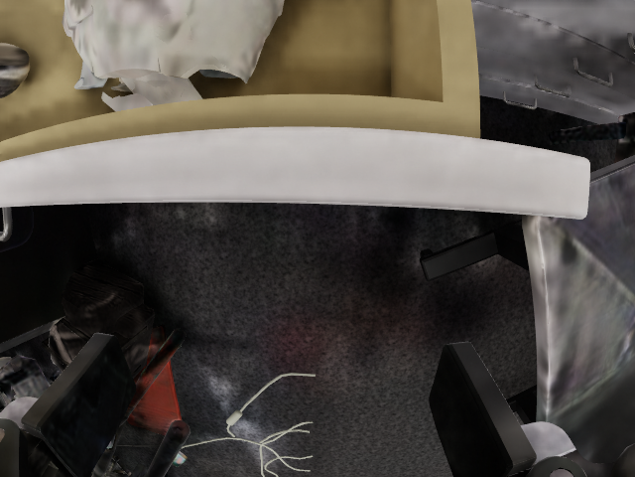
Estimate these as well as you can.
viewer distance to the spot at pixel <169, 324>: 101.6 centimetres
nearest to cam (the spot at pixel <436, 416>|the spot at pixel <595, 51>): the spot at pixel <436, 416>
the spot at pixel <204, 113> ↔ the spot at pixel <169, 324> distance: 110.2 centimetres
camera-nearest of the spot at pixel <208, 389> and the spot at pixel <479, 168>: the spot at pixel <479, 168>
